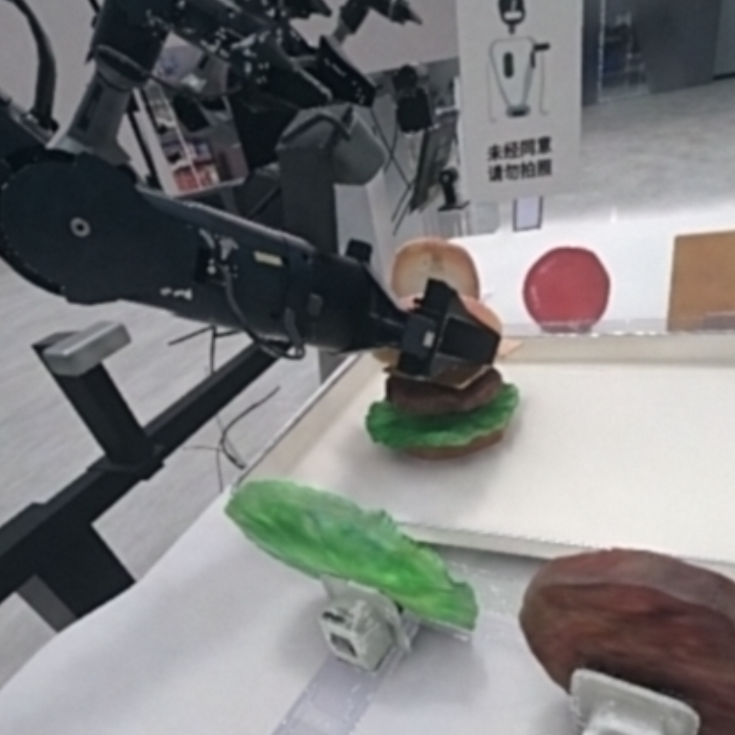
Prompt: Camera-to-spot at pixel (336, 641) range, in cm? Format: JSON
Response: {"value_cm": 22.3}

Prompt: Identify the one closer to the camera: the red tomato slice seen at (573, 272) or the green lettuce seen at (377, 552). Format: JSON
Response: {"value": "green lettuce"}

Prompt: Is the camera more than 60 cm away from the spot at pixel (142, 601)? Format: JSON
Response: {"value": false}

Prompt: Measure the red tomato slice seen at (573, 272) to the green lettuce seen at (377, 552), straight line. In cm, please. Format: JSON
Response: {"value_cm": 35.5}

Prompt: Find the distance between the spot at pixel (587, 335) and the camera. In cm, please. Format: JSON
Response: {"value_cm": 43.9}

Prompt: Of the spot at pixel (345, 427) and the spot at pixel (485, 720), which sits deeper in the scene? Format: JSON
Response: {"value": "spot at pixel (345, 427)"}

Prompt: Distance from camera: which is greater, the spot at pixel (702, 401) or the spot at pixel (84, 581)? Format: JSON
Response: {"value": "spot at pixel (84, 581)"}

